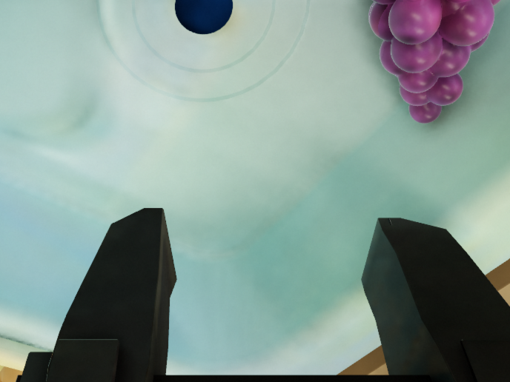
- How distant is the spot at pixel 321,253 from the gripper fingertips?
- 7.6 cm
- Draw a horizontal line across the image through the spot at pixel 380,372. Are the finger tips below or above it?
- above
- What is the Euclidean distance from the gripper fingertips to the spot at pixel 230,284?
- 10.9 cm
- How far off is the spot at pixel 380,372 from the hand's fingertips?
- 33.8 cm
